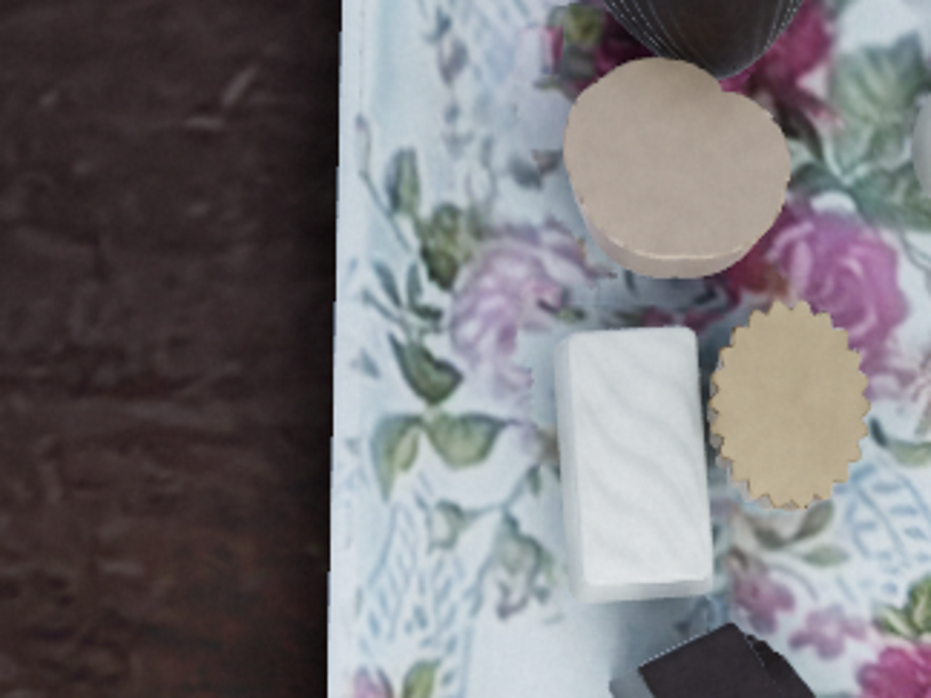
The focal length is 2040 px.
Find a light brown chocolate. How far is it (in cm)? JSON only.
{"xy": [647, 127], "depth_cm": 26.2}
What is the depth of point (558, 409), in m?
0.269
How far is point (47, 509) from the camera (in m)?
0.266
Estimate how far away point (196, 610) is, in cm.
26.7
